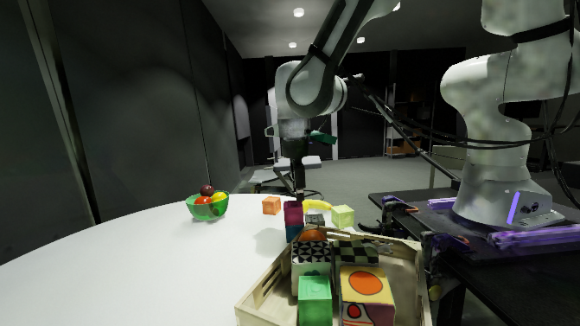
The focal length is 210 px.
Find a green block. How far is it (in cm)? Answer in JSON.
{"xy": [316, 303], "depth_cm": 34.1}
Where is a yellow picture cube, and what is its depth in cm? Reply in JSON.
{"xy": [368, 322], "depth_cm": 30.1}
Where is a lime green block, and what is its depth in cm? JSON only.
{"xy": [339, 214], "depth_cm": 65.0}
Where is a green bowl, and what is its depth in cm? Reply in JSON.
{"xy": [212, 209], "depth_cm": 72.9}
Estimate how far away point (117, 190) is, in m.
1.126
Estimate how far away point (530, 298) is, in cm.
34.7
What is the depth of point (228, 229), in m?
0.703
